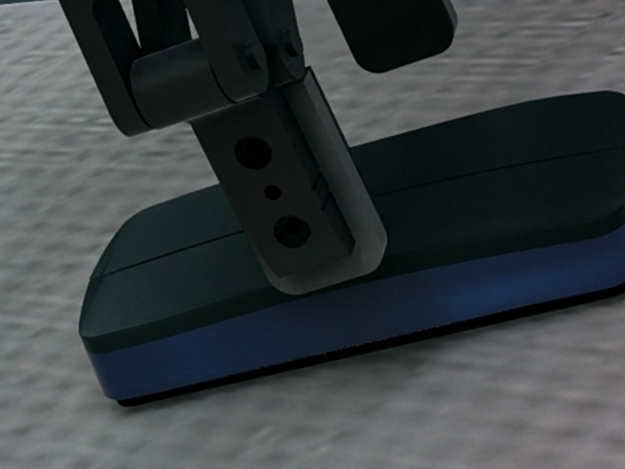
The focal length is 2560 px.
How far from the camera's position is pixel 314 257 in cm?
44.0

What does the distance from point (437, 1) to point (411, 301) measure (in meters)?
0.08

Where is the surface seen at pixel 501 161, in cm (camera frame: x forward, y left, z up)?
(49.0, -3.6, 1.4)

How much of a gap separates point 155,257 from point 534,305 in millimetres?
82

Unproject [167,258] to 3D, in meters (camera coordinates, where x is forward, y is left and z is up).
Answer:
(0.506, 0.029, -0.005)

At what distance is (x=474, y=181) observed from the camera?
19.12 inches

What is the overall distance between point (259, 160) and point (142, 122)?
2.9 centimetres

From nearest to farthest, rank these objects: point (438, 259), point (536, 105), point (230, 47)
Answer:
point (230, 47)
point (438, 259)
point (536, 105)

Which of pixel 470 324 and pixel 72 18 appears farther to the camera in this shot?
pixel 470 324

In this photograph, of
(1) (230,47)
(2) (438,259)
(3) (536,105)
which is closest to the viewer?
(1) (230,47)

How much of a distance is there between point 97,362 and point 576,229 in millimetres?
98

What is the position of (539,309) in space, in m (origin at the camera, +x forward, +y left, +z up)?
(0.471, -0.042, -0.014)

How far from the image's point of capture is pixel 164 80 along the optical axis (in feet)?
1.34

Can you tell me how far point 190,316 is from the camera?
48.1cm

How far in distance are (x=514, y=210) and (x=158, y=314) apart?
0.232ft

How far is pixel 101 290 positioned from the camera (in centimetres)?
50.7

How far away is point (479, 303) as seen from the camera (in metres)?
0.47

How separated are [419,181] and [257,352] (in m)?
0.05

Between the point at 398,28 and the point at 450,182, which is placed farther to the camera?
the point at 398,28

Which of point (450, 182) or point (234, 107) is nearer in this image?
point (234, 107)

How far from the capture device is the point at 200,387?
49.2 cm

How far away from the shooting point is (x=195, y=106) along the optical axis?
1.341ft

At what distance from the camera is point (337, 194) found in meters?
0.44
